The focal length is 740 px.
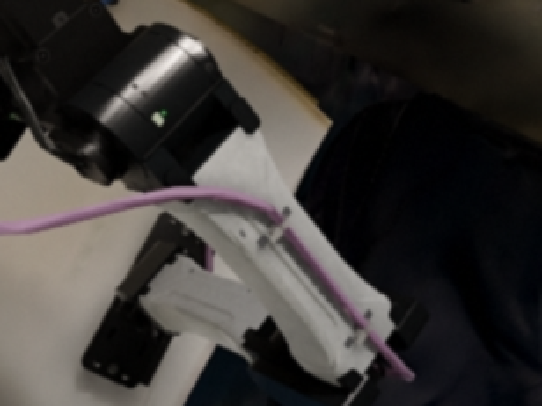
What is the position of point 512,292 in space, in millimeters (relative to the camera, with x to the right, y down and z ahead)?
(330, 122, 995)

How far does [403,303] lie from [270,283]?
0.111 meters

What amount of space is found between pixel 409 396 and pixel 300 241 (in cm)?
60.3

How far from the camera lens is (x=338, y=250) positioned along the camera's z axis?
105.9cm

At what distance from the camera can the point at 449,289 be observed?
1.024 meters

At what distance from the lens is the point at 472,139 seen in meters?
1.081

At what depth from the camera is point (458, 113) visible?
3.581 feet

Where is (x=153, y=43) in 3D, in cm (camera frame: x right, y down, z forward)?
(-5.9, -8.2, 37.7)

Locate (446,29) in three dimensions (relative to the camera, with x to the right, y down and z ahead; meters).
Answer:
(0.410, -0.407, 1.678)

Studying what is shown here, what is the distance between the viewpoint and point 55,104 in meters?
0.395

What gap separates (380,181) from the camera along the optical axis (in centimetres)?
105.6

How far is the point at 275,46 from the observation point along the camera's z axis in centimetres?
186.0

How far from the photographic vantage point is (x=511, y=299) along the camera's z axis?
3.268 ft

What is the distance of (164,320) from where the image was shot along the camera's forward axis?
0.720m
